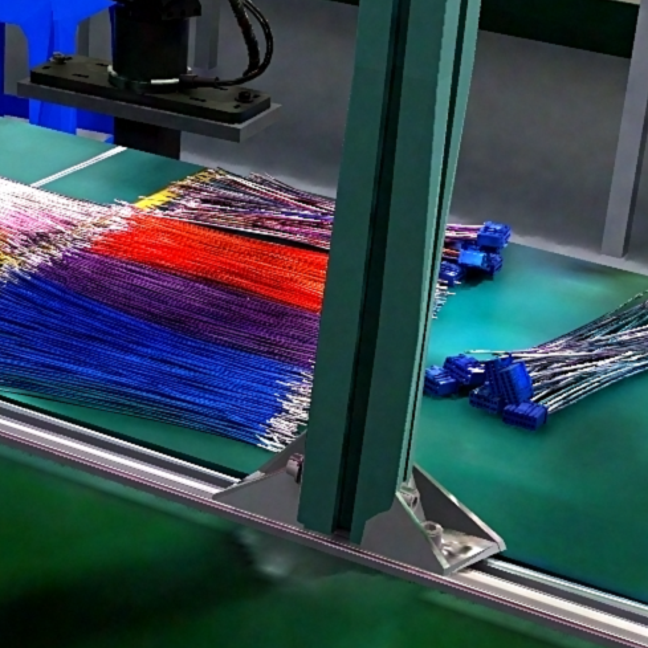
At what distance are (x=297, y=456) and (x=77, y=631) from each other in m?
0.151

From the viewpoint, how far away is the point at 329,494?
0.860 meters

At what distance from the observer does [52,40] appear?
2.893 m

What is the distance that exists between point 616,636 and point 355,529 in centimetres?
13.7

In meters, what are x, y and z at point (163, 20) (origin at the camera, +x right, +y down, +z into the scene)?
(-0.130, -0.247, 1.430)

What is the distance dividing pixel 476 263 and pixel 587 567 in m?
0.350

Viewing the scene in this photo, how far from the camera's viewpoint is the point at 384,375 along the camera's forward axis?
0.823 m

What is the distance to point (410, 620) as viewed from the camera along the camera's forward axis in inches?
32.01

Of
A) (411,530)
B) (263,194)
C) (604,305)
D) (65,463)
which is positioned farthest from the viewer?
(263,194)

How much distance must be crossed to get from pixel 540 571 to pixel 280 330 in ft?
0.877

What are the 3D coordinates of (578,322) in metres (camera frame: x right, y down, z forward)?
(0.164, -0.001, 1.142)

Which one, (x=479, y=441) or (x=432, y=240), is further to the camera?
(x=479, y=441)

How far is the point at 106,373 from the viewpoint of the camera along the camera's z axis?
39.29 inches

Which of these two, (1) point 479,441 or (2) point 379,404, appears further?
(1) point 479,441

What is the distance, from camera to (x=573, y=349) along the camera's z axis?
1062 mm

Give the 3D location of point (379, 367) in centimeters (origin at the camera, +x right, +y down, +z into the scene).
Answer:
(2.6, 2.0, 82.2)

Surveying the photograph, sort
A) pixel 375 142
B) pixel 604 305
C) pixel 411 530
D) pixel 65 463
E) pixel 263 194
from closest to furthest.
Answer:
pixel 375 142, pixel 411 530, pixel 65 463, pixel 604 305, pixel 263 194

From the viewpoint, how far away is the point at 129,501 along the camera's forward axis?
2.921ft

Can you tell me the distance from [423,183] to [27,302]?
365mm

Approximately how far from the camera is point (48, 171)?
4.343 ft

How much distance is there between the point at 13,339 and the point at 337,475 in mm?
263

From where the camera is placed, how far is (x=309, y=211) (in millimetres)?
1241

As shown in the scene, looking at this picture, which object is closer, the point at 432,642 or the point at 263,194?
the point at 432,642
